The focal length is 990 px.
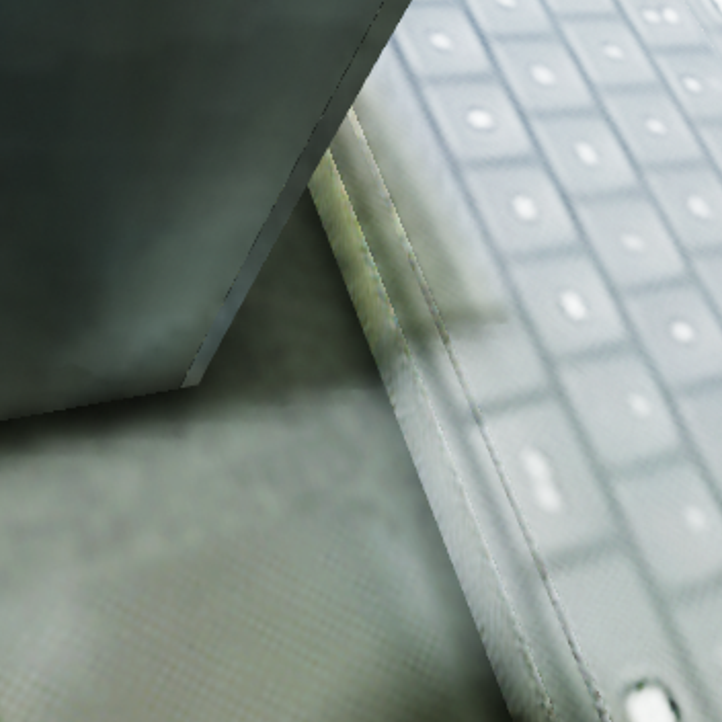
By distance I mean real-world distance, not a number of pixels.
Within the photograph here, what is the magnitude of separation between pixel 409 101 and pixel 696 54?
0.078 metres

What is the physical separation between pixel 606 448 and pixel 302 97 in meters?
0.086

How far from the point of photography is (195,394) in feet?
0.501

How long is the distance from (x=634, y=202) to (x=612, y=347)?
35mm

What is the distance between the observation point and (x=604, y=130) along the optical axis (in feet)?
0.639

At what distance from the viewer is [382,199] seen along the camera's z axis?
171mm

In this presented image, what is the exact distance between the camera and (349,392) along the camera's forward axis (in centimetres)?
16.3

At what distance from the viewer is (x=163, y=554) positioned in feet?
0.457

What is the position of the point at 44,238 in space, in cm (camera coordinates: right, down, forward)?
(-3.3, -1.3, 10.3)

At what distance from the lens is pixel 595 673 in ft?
0.459

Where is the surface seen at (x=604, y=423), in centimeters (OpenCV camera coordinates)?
(3.9, 1.0, 16.1)

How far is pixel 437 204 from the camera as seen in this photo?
171 millimetres

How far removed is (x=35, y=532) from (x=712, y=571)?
10.0cm

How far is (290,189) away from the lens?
4.38 inches

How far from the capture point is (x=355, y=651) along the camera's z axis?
14.3cm

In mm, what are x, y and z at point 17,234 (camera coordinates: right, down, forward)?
(-35, -13, 101)

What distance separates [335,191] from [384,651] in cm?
7.7
